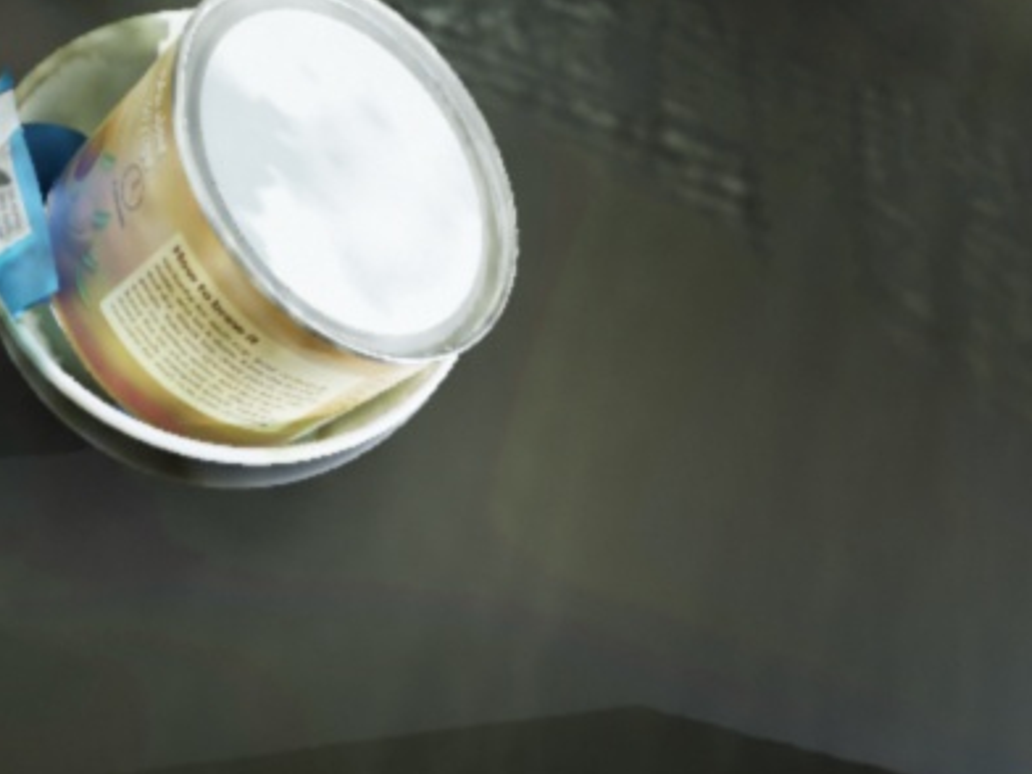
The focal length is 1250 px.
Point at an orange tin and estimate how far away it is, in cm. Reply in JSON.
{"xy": [251, 356], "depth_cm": 24.9}
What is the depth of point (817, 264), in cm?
40.1
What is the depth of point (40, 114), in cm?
28.6
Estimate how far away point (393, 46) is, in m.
0.275
